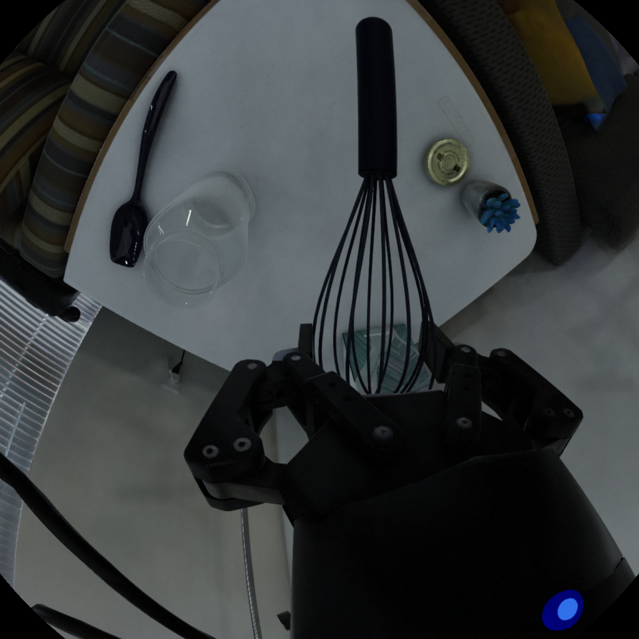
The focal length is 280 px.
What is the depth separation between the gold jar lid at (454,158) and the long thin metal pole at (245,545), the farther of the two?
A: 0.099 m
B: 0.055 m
A

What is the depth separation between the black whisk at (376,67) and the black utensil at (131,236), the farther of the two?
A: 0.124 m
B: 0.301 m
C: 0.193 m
C

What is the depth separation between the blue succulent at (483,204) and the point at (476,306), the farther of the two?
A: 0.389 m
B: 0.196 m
A

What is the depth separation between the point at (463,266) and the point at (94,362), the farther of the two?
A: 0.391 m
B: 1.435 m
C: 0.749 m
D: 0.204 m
D

